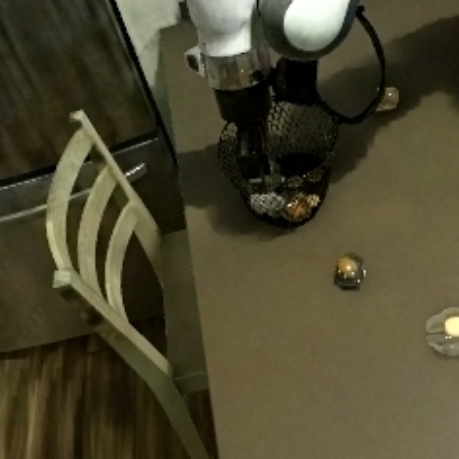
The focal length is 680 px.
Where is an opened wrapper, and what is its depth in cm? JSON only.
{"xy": [438, 341], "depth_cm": 77.2}
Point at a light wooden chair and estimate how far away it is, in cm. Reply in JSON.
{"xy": [107, 321], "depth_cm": 102.8}
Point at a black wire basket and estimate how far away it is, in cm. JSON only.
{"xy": [292, 156], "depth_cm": 107.7}
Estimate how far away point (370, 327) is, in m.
0.815
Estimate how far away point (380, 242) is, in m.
0.908
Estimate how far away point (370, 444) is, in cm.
71.2
